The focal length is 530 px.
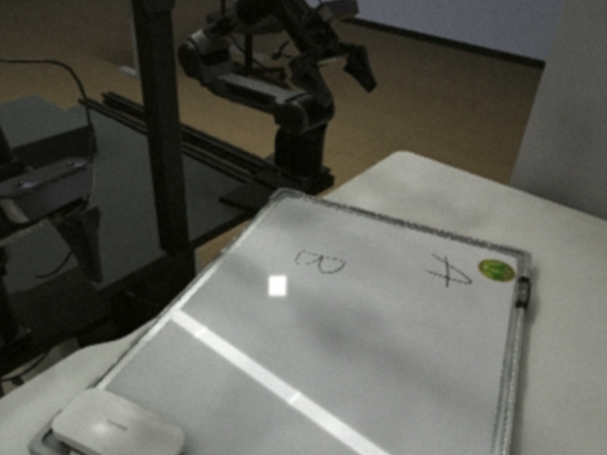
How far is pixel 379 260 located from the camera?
82.2 centimetres

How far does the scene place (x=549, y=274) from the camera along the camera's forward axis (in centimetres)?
84.1

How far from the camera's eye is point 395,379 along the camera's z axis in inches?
24.80

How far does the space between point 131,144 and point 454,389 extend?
0.898 metres

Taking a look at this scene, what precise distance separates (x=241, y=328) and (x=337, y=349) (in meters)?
0.126

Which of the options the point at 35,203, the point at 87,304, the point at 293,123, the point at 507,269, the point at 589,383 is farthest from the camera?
the point at 293,123

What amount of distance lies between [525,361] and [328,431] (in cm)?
28.7

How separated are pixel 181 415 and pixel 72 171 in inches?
11.59

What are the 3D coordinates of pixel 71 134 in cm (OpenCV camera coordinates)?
(-48.1, -19.3, 109.6)

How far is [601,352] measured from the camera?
2.315 feet

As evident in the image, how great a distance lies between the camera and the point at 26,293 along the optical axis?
2.459ft

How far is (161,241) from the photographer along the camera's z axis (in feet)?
2.862

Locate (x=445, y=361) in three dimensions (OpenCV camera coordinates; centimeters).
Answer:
(17.4, 16.4, 65.8)

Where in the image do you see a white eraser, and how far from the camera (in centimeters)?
[152, 436], 51.7 centimeters

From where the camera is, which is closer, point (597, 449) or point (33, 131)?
point (597, 449)

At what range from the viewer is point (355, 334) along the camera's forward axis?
2.256 feet

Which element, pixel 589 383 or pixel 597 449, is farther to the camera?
pixel 589 383

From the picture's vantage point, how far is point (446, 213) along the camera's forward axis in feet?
3.197
